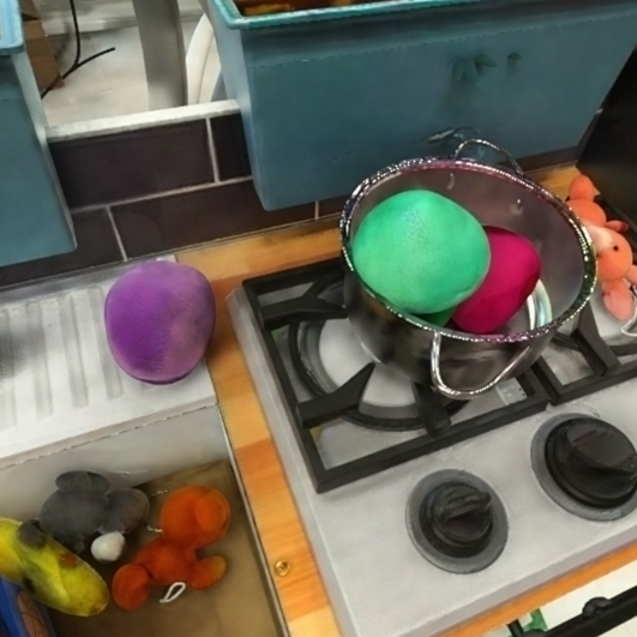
1. How far would I have to move to get from the green ball at [398, 251] to the point at [91, 44] in a straight line?
A: 1.134m
B: 1.737m
C: 2.660m
B: 1.737m
2. Say whether the coral plush toy at [613, 256] is located less than 0.59m from the camera that shot this.
A: No
B: Yes
B: Yes
3. Could you tell me how far apart the coral plush toy at [613, 256] and the gray plush toy at [73, 520] really are?
A: 0.087m
B: 0.699m
C: 0.174m
D: 0.349m
D: 0.349m
4. Tell me the distance between the camera and the green ball at [398, 251].
A: 0.484m
B: 0.241m
B: 0.241m
